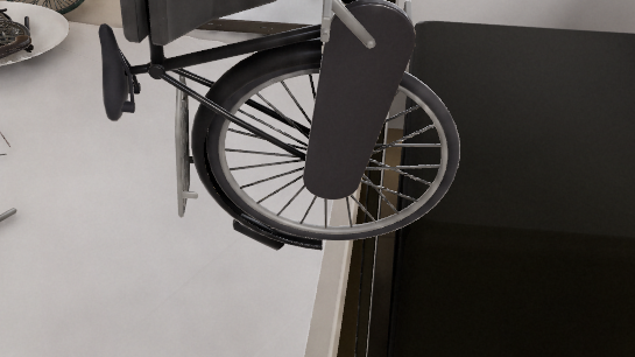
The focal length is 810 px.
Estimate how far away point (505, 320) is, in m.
1.077
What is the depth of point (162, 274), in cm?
38.0
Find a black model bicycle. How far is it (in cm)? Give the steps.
Pixel: (381, 57)
Edges: (102, 93), (435, 93)
Size in the image = 435 − 102 = 333 px
Physical size ≈ 8.2 cm
Depth = focal length × physical size ÷ size in the image = 810 × 8.2 ÷ 333 = 19.9 cm
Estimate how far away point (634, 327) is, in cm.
106.2
